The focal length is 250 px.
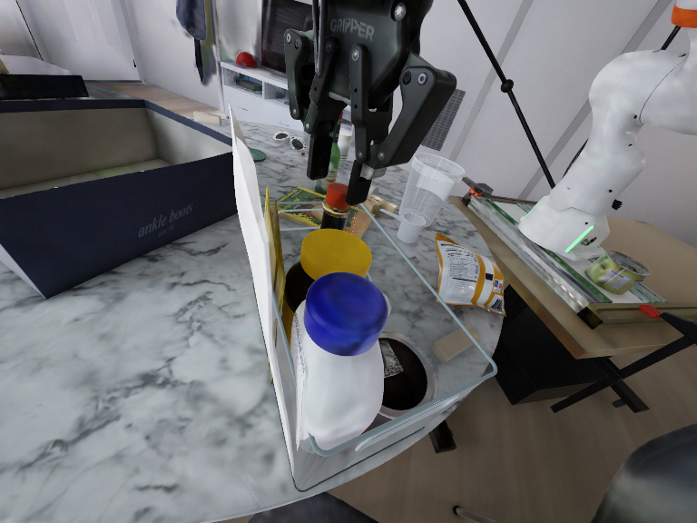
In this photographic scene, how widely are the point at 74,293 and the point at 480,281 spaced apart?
1.721 feet

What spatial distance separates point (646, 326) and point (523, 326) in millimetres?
644

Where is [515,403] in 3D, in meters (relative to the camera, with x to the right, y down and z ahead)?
(0.665, 0.564, 1.007)

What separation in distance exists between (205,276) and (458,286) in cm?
36.4

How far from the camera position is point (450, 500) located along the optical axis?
2.707 feet

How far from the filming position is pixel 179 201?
0.361m

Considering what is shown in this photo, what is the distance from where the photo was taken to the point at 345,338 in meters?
0.102

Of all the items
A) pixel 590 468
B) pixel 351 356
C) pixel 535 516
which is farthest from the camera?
pixel 590 468

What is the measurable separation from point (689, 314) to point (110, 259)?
3.534ft

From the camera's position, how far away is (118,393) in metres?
0.231

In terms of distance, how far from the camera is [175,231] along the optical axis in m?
0.382

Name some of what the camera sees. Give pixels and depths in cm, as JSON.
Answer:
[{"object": "snack packet", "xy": [477, 286], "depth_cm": 38.6}]

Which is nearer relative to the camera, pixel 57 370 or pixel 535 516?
pixel 57 370

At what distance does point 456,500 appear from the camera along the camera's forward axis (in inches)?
32.60

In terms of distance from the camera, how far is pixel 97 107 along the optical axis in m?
0.444

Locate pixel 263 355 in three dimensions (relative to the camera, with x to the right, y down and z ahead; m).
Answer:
(-0.096, 0.106, 0.287)

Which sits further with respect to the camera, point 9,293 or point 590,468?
point 590,468

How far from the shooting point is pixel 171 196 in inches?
13.70
